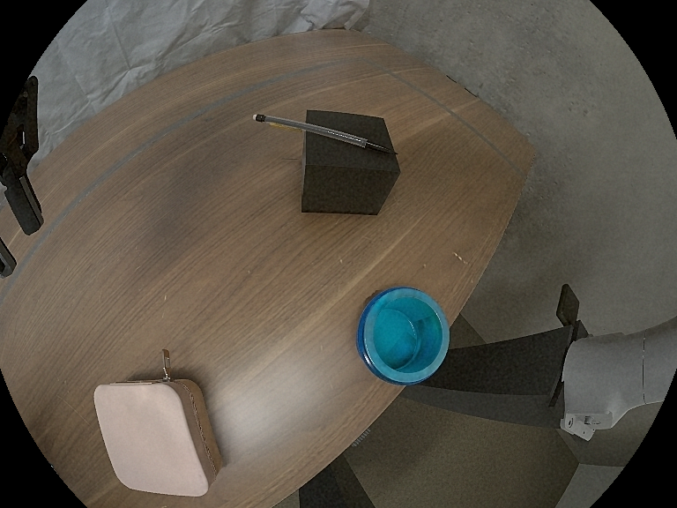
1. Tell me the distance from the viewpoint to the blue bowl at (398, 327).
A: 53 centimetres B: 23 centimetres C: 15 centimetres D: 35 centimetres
B
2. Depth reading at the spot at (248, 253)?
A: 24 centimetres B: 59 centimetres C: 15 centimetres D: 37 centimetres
A
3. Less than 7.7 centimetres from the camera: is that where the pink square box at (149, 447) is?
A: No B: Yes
A
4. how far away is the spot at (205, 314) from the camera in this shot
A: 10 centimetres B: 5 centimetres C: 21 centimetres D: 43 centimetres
C
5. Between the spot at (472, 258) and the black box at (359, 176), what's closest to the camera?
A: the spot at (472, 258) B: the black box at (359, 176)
B
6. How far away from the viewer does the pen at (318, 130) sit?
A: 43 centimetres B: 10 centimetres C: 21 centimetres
C
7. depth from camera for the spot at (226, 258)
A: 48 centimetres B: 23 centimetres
B
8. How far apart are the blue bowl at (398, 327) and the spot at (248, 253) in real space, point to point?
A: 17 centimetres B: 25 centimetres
A
